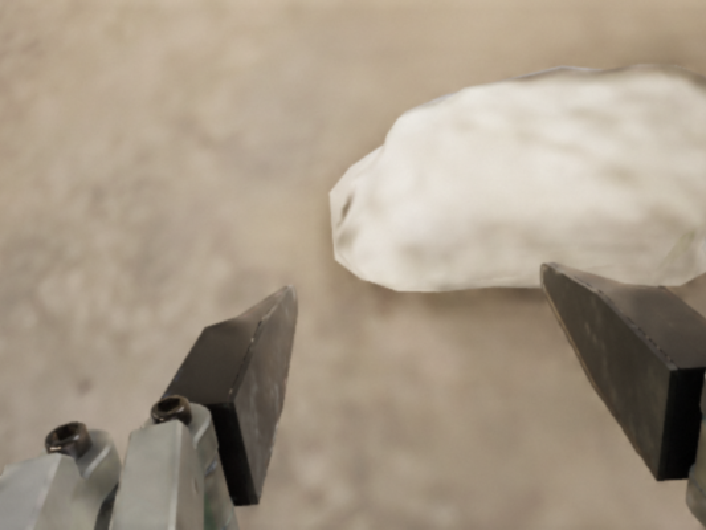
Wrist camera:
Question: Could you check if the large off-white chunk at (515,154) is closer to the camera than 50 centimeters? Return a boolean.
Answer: True

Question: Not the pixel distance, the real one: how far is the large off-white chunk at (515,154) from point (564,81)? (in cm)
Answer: 4.6

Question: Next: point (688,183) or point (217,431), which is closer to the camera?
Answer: point (217,431)

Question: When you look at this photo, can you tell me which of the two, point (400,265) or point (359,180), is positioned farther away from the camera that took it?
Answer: point (359,180)

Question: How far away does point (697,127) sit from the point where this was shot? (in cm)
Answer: 19.4

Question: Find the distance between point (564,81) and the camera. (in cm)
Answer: 21.4

